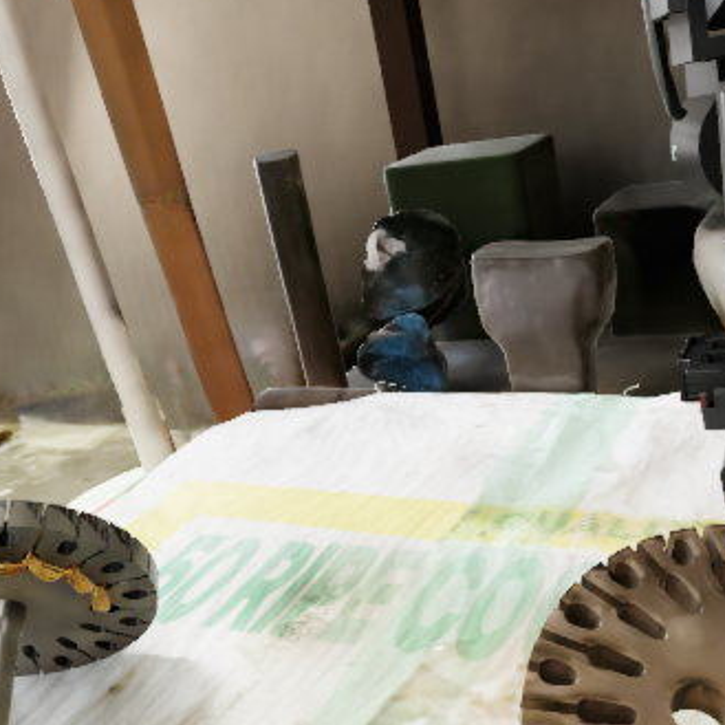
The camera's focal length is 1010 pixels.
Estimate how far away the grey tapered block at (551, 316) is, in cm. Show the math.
Real span ≈ 9.5 cm
Endpoints: (482, 320), (612, 314)
Span in the image = √((612 - 482)² + (320 - 314)²) = 130 px
Distance = focal length × real span / span in the image = 1010 × 9.5 / 130 = 73.8 cm
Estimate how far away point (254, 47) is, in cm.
136.9
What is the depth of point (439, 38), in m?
1.258
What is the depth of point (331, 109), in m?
1.356
